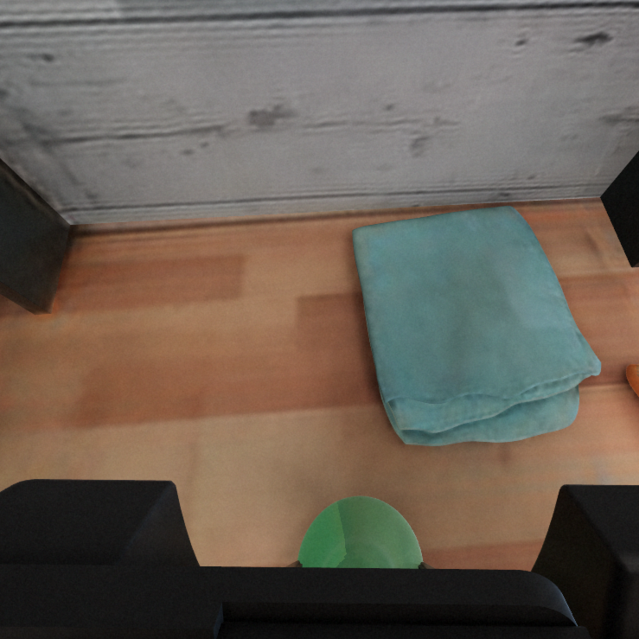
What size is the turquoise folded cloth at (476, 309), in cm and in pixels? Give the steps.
Physical span: about 12.3 cm
Edge pixels: (459, 211), (501, 442)
Span in the image = sqrt((501 - 459)^2 + (442 - 211)^2) = 235 px
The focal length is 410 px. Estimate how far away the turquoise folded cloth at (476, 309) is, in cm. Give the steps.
Distance from the camera = focal length * physical span / span in the image = 410 * 12.3 / 235 = 21.5 cm
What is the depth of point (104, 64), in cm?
16.0
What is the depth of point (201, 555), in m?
0.168
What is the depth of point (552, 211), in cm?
25.1
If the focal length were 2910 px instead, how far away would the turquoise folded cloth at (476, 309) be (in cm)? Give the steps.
Distance from the camera = focal length * physical span / span in the image = 2910 * 12.3 / 235 = 152.3 cm
